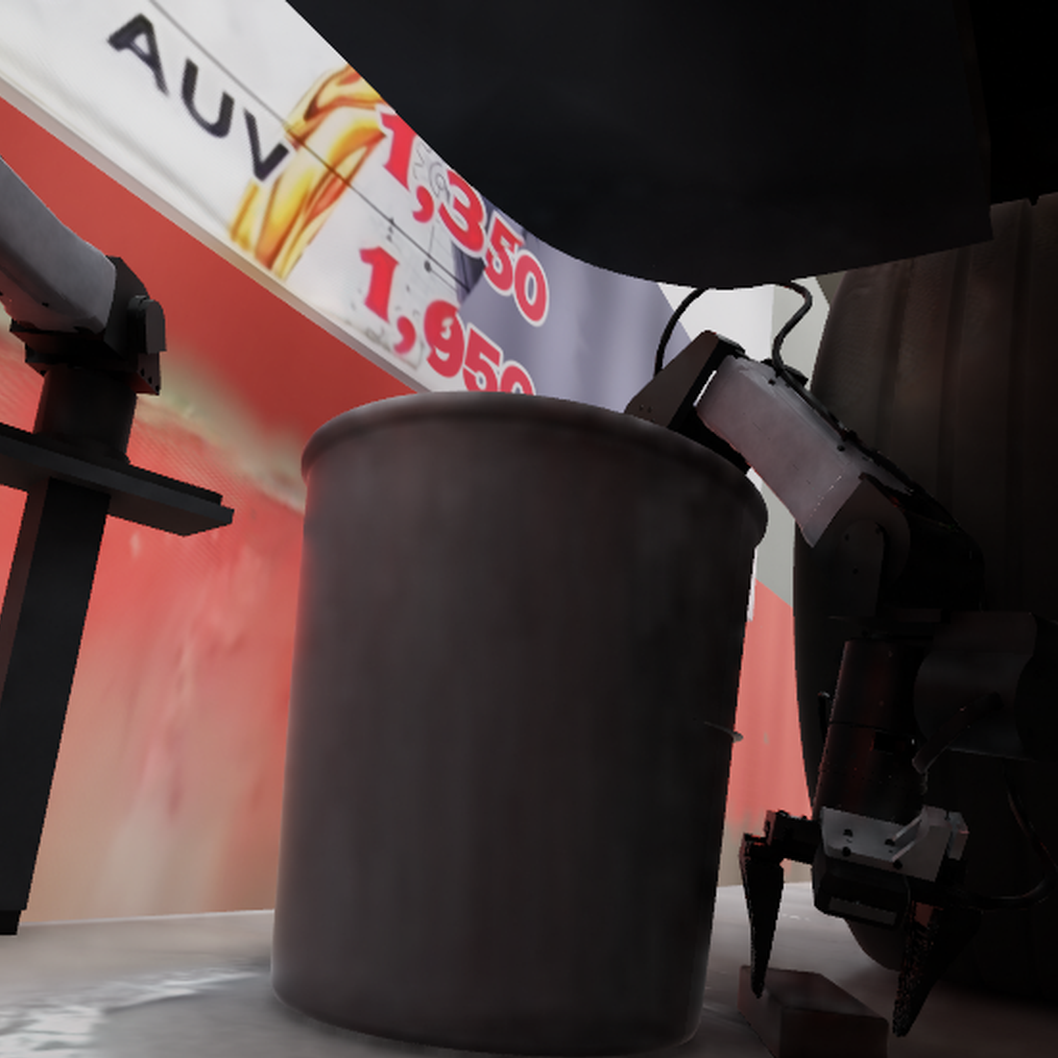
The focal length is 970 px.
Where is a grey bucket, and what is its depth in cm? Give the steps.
Position in the image: (586, 851)
Opposite edges: (500, 1054), (540, 395)
Apparent span = √((540 − 500)² + (1054 − 395)²) = 660 px
True span ≈ 31.0 cm
Distance = focal length × true span / apparent span = 970 × 31.0 / 660 = 45.6 cm
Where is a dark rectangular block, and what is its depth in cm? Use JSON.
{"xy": [801, 1003], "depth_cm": 51.7}
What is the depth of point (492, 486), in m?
0.467
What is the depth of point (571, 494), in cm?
46.9
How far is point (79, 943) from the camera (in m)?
0.626
